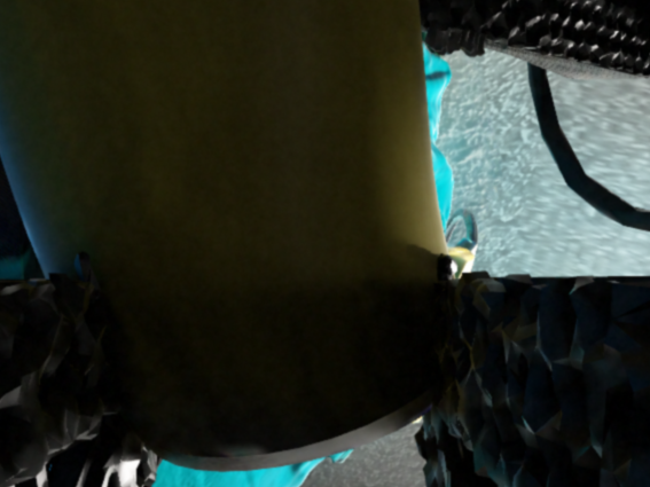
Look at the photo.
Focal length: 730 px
Input: The point at (x=280, y=304) is less than 10 cm from camera, true?
Output: yes
Input: please estimate depth for the point at (x=314, y=177)
Answer in a sentence.
Output: The point at (x=314, y=177) appears at a camera distance of 6.1 cm.
Input: The point at (x=322, y=118) — depth? Answer in a sentence.
Output: In this image, the depth of the point at (x=322, y=118) is roughly 6.1 cm.
Input: From the viewpoint of this shot, is the point at (x=123, y=225) under 4.6 cm away?
Output: no
Input: what is distance of the point at (x=396, y=57) to the camera
Answer in a sentence.
Output: The point at (x=396, y=57) lies at roughly 6.5 cm from the camera.
Input: What is the depth value of the point at (x=409, y=108)? Answer in a sentence.
Output: The camera sees the point at (x=409, y=108) at a depth of 6.7 cm.
Input: How far is it from the point at (x=280, y=304) over to the point at (x=123, y=225)? Answer in a sentence.
Output: From the point at (x=280, y=304) to the point at (x=123, y=225) it is 1.4 cm.
